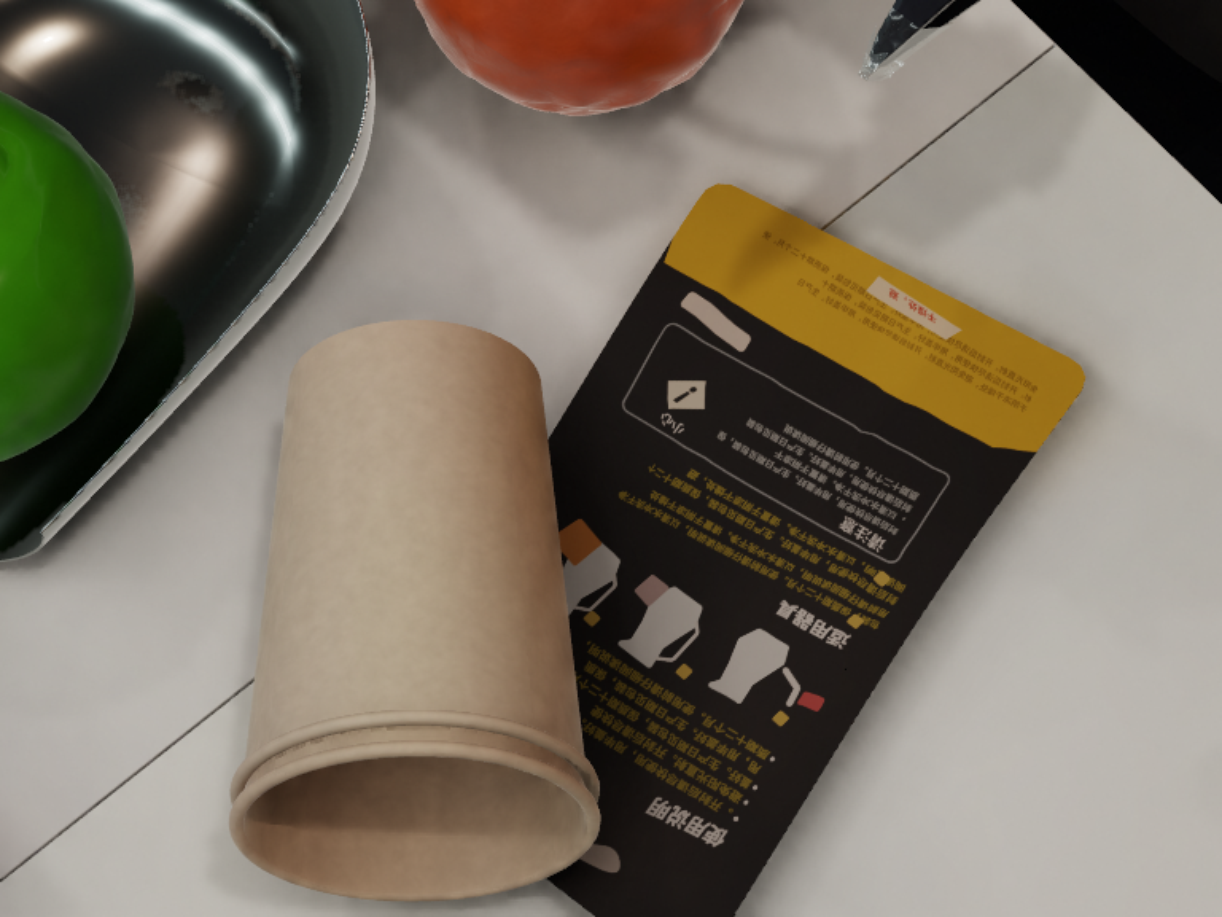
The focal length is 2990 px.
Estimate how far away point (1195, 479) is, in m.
0.639
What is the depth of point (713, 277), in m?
0.656
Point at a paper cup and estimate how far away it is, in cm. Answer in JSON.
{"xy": [443, 809], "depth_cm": 61.4}
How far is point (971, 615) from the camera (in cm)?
63.2
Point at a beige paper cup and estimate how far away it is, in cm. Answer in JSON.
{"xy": [382, 526], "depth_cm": 57.7}
